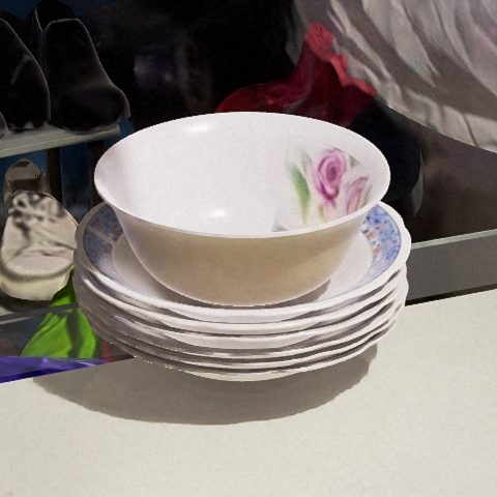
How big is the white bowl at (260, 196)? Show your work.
Actual span ≈ 15.3 cm
Edge pixels: (113, 210), (369, 210)
Apparent span = 369 - 113 = 256 px
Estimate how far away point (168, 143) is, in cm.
118.3
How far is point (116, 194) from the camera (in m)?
1.129
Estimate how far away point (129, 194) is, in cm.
114.9
